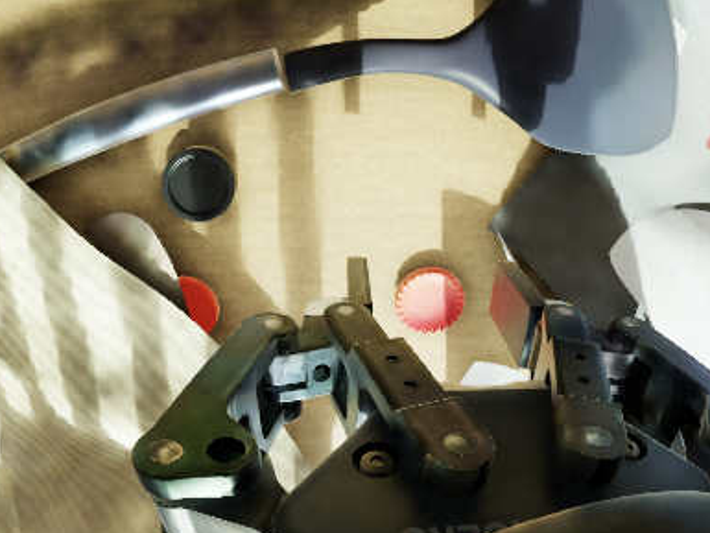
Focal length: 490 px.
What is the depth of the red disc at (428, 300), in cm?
22.7
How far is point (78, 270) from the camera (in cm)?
17.6
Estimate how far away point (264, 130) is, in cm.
18.3
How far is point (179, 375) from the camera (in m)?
0.205
